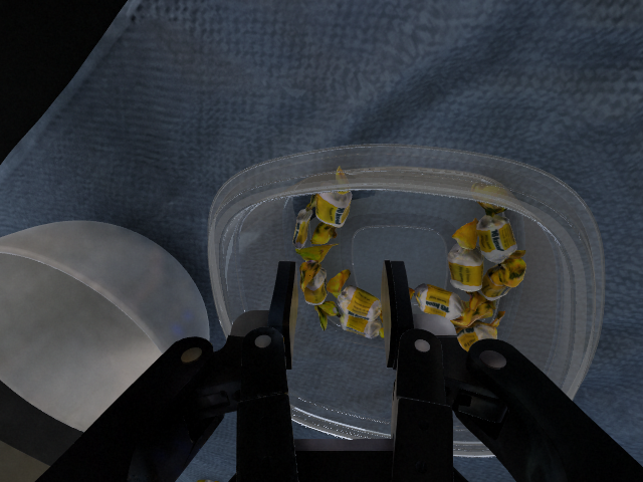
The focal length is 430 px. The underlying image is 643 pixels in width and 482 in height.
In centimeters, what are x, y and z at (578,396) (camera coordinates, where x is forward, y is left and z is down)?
(26.3, -15.9, 9.6)

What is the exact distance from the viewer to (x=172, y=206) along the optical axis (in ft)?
0.88

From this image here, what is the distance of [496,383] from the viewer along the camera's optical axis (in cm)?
10.8

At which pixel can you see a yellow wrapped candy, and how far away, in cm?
[330,213], 22.2 cm

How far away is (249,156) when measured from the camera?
0.24 m

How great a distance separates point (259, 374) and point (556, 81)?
6.33 inches

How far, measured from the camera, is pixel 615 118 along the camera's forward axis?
17.0 cm

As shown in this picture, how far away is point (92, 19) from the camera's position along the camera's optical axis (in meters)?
0.22

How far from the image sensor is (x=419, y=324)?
13.4 cm

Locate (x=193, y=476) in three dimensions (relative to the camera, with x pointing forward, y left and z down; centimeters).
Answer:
(46.6, 13.8, 25.4)

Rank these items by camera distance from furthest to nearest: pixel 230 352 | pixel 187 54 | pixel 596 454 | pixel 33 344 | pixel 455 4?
pixel 33 344, pixel 187 54, pixel 455 4, pixel 230 352, pixel 596 454

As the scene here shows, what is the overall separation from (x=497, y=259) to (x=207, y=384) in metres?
0.15

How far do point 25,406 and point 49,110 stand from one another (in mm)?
400

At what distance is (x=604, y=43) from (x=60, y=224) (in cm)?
27.7

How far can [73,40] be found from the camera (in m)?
0.23

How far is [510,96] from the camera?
0.18 meters

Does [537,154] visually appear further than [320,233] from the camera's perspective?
No
